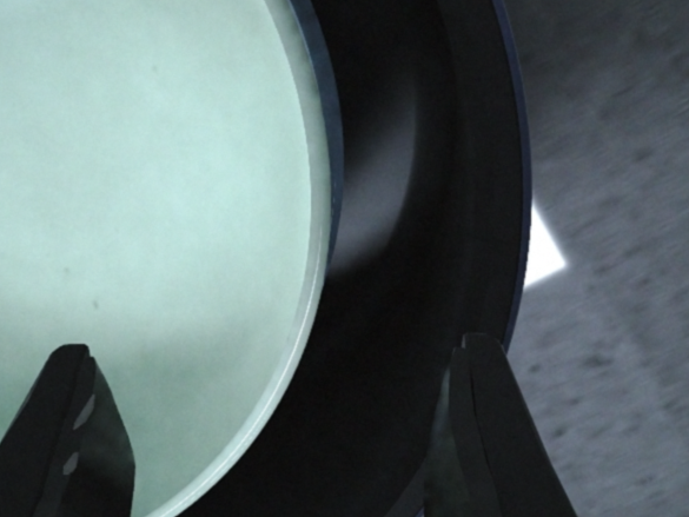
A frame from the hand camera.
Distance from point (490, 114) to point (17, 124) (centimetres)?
10.7
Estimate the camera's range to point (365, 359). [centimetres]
21.9
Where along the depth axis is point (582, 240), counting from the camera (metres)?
0.224
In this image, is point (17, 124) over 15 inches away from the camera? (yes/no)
no
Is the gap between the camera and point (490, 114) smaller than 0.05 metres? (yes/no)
no
